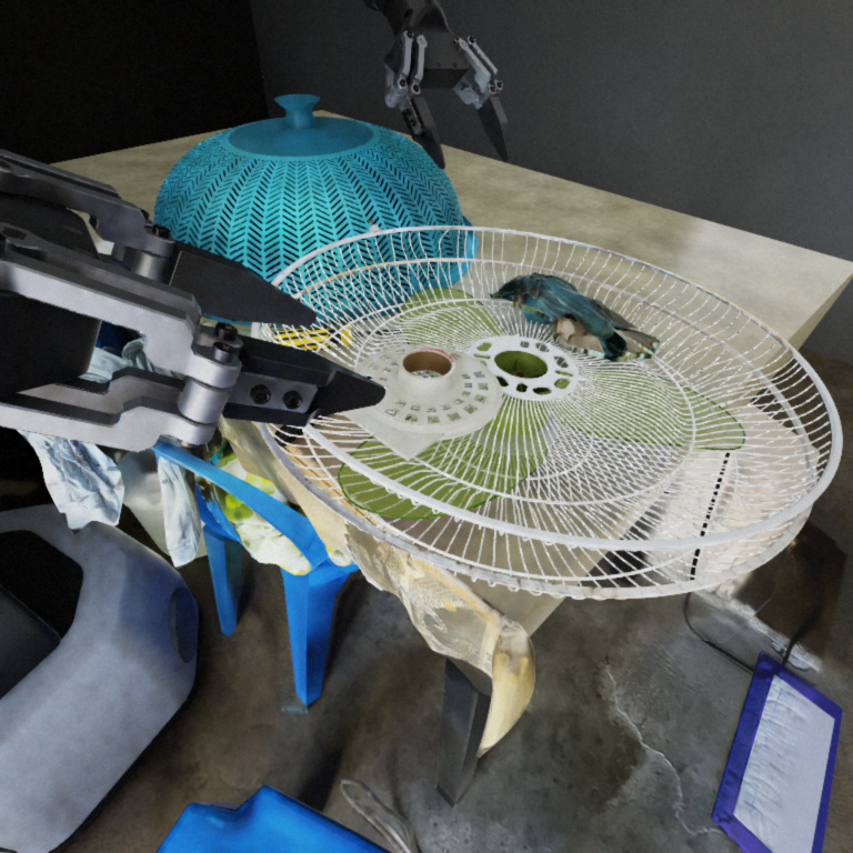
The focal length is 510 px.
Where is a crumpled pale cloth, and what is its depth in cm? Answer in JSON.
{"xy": [81, 477], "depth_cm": 58.6}
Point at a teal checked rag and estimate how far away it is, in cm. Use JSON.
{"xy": [552, 299], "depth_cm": 48.2}
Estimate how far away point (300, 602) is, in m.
0.805
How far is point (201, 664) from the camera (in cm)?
100.3
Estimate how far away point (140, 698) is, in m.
0.824
